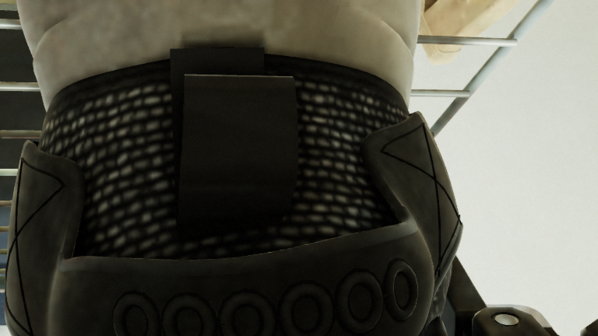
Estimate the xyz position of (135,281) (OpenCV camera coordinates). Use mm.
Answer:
(-21, 14, 87)

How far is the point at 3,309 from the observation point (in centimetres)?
72.0

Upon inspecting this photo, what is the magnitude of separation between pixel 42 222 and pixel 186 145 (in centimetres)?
3.1

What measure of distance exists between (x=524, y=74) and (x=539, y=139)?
0.379 feet

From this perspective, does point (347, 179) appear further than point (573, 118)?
No

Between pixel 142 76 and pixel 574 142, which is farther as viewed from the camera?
pixel 574 142

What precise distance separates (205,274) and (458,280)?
79 mm

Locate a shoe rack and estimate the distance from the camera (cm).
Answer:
(527, 22), 20.4 cm

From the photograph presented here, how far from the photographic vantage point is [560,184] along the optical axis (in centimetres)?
101.1

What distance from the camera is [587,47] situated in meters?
1.150

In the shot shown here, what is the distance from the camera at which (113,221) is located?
0.106 metres

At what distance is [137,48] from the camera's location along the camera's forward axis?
110 millimetres

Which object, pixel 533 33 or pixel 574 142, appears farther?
pixel 533 33

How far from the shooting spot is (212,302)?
0.278 feet

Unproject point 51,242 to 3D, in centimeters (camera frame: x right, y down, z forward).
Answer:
(-3.9, 1.2, 10.7)

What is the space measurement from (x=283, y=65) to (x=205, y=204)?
0.029 metres

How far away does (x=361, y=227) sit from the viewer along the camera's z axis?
10.8 centimetres

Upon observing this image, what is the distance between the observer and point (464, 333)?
133mm
